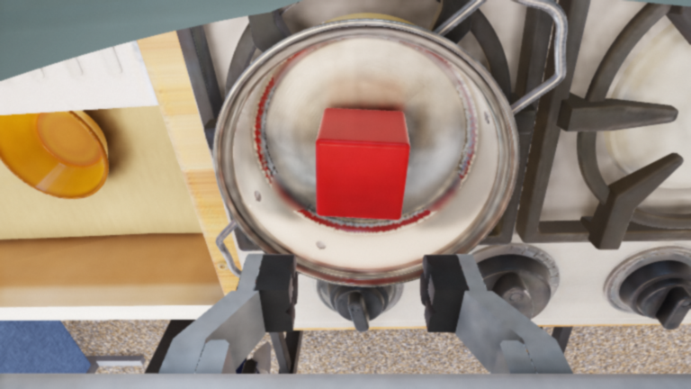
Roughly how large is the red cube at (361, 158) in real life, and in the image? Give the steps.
True size ≈ 3.9 cm
Endpoints: (359, 217), (364, 109)
Size in pixels = √((364 − 359)² + (217 − 109)²) = 108 px
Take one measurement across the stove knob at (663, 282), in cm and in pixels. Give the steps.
True size ≈ 3.3 cm
Endpoints: (645, 316), (675, 260)
Size in pixels = √((675 − 645)² + (316 − 260)²) = 64 px
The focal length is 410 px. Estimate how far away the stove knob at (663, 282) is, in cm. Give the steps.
Distance = focal length × true size / size in pixels = 410 × 3.3 / 64 = 21.1 cm
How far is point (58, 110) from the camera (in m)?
0.19
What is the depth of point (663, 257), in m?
0.21
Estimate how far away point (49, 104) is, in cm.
19.2
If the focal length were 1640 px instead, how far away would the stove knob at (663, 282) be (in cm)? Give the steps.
Distance = focal length × true size / size in pixels = 1640 × 3.3 / 64 = 84.6 cm
